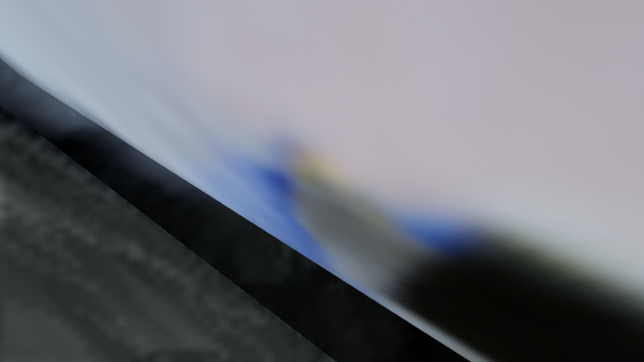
distance camera pixel (249,126)
Round it.
Answer:
47cm
Which has the lower depth value, pixel (227,142) or pixel (598,215)?
Answer:
pixel (598,215)
Distance of pixel (305,163) from camera < 110cm?
Answer:
yes
Need the camera-distance difference: pixel (397,256) minus pixel (177,39). Round it.
Answer:
16cm
